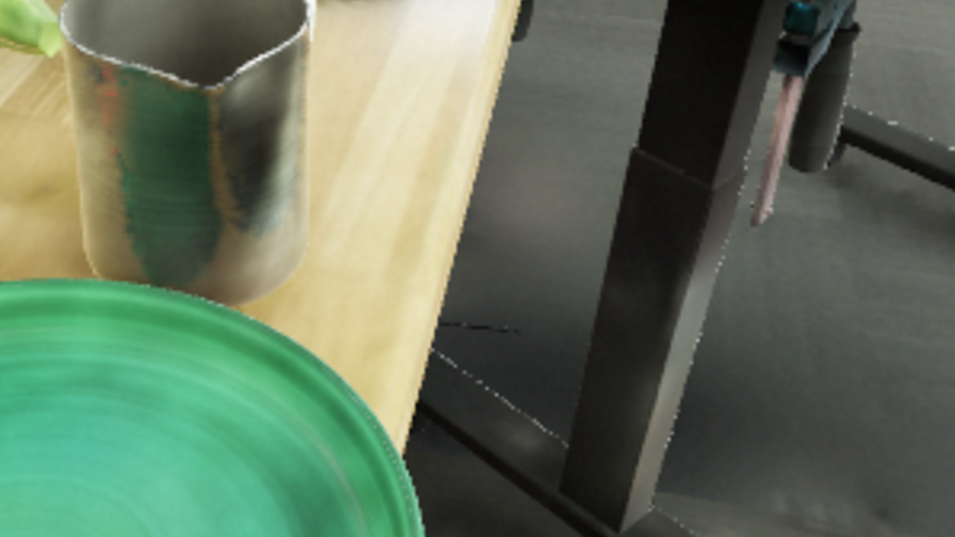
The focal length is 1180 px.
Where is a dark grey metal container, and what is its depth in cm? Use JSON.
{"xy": [225, 177], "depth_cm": 32.0}
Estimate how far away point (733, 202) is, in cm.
94.3
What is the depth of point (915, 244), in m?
1.695
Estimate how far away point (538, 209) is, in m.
1.749
